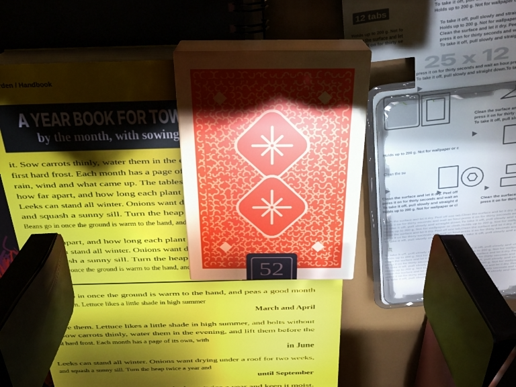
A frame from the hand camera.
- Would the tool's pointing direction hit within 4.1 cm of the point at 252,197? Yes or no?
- yes
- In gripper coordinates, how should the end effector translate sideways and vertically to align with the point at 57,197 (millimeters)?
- left 81 mm; down 28 mm
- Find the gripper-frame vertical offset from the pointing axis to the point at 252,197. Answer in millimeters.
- down 18 mm
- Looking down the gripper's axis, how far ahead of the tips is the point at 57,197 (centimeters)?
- 7.8 cm
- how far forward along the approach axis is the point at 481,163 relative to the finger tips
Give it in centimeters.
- 10.2 cm
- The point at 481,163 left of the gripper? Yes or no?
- no
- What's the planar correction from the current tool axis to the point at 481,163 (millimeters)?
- right 102 mm; down 23 mm
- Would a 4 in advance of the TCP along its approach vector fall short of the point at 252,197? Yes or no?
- no
